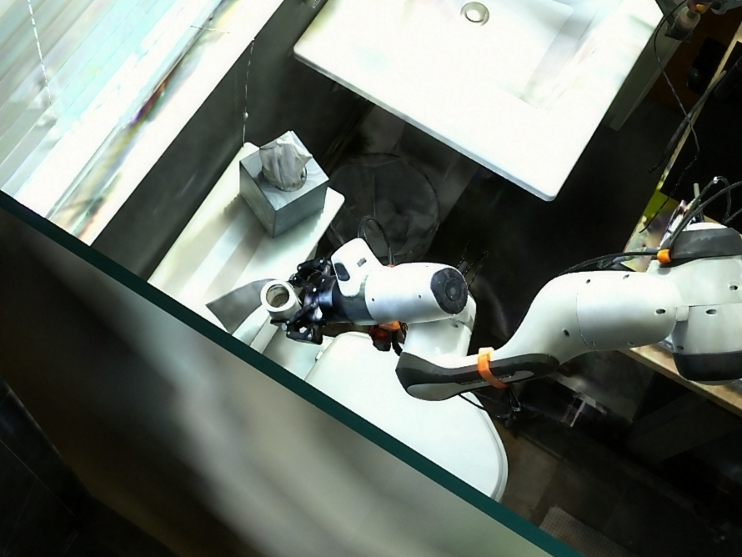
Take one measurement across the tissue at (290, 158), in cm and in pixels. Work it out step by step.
True size ≈ 8.4 cm
Edges: (264, 174), (305, 150)
Size in pixels = sqrt((305 - 264)^2 + (174 - 150)^2) = 48 px
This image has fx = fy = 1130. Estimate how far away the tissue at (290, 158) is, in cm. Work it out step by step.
Depth = focal length * true size / size in pixels = 1130 * 8.4 / 48 = 197.8 cm
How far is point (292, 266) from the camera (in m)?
2.012
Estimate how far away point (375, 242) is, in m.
2.746
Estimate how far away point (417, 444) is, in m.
2.279
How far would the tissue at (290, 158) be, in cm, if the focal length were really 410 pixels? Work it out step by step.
Depth = focal length * true size / size in pixels = 410 * 8.4 / 48 = 71.8 cm
